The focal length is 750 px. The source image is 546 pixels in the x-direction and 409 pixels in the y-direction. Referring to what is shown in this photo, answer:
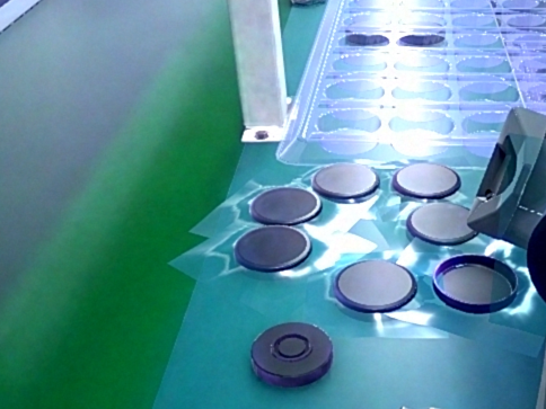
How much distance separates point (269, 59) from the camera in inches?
30.58

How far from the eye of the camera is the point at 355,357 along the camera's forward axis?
501 millimetres

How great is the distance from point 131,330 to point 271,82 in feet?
1.11

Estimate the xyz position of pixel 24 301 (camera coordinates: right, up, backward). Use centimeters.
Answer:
(-18.7, -7.5, -58.9)

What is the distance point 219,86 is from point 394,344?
0.51 meters

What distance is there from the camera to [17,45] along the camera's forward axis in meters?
1.10

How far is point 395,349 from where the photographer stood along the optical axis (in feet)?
1.65

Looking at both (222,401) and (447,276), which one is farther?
(447,276)

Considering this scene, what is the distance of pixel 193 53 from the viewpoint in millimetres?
1034

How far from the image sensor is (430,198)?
2.144 feet

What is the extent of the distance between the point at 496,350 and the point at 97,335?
282 mm

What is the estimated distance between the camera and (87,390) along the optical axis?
49.9 centimetres

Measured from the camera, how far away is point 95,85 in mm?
957

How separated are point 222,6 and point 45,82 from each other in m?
0.35

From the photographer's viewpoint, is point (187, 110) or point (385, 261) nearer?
point (385, 261)

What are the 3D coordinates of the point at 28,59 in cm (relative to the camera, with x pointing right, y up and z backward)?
(-31.8, 18.9, -104.9)

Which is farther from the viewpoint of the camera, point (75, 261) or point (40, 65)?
point (40, 65)
